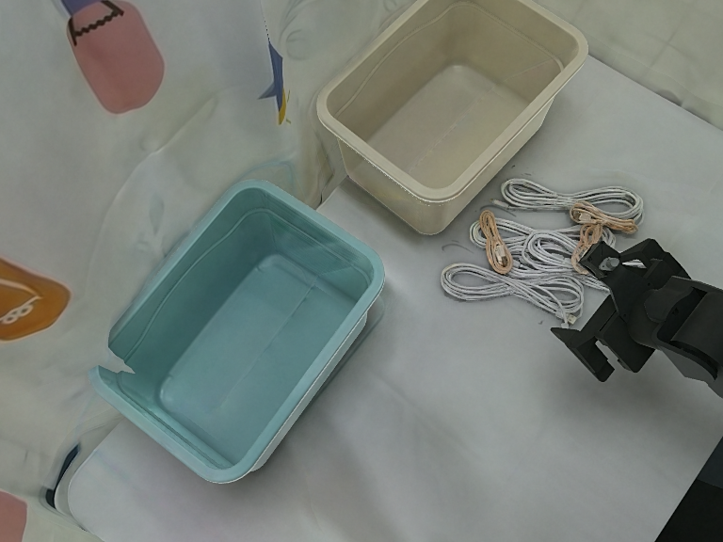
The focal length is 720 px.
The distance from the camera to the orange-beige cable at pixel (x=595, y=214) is 991 mm.
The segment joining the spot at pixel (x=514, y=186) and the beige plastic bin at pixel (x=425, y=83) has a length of 213 mm.
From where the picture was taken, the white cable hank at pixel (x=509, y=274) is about 976 mm away.
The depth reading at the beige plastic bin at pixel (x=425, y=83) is 1096 mm.
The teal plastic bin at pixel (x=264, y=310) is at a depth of 977 mm.
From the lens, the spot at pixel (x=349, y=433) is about 917 mm away.
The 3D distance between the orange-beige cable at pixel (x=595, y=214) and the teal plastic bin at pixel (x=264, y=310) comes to 468 mm.
